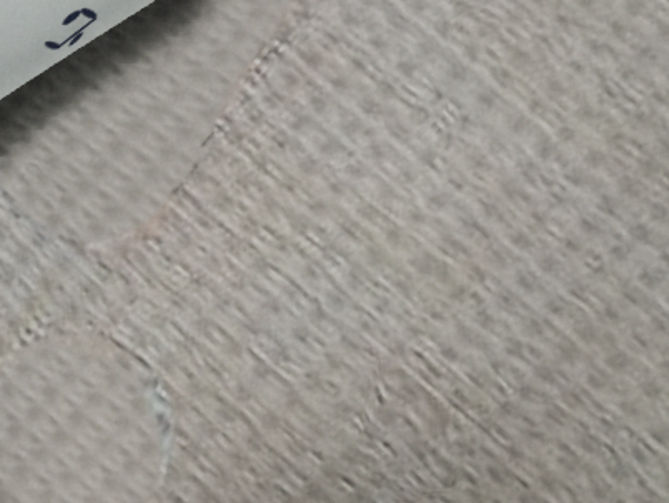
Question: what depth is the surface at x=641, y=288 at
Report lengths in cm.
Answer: 23.7cm or so.

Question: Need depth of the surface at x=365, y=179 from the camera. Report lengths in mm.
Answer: Somewhere near 245mm.

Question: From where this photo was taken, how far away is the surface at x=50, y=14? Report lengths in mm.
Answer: Roughly 212mm from the viewpoint.

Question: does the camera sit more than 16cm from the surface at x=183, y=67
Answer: yep

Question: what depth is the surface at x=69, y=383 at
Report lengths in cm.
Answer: The depth is 24.5cm.

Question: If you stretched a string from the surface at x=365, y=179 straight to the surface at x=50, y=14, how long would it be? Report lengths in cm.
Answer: I'd say 9.8cm.

